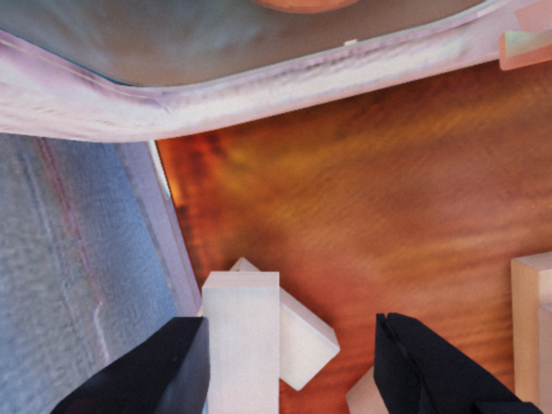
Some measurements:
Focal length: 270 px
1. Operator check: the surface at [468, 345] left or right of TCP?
Right
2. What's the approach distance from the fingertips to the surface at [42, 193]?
Approx. 13.2 cm
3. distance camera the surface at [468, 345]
Approx. 13.9 cm
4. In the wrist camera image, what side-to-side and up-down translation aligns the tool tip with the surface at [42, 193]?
19.0 cm to the left, 2.9 cm up
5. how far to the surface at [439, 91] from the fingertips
Approx. 11.7 cm
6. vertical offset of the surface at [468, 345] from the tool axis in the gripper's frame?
3.9 cm down
